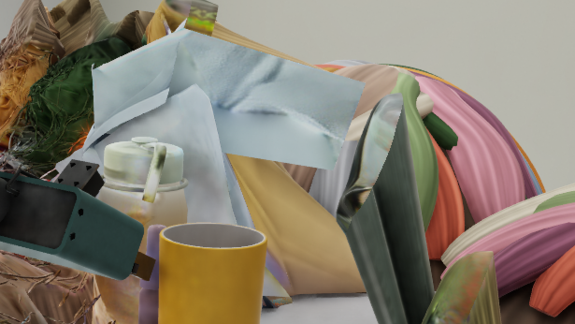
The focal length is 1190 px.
**Question:** depth from camera for the folded paper at column 311, row 120
In inches, please.
**Answer:** 39.7 inches

**Question:** The dark grey-green bag at column 388, row 214 vs the spot at pixel column 251, row 176: is the first one nearer the camera? Yes or no?
**Answer:** yes

**Question:** Need to know the nearer one: the spot at pixel column 272, row 119 or the spot at pixel column 54, row 94.
**Answer:** the spot at pixel column 272, row 119

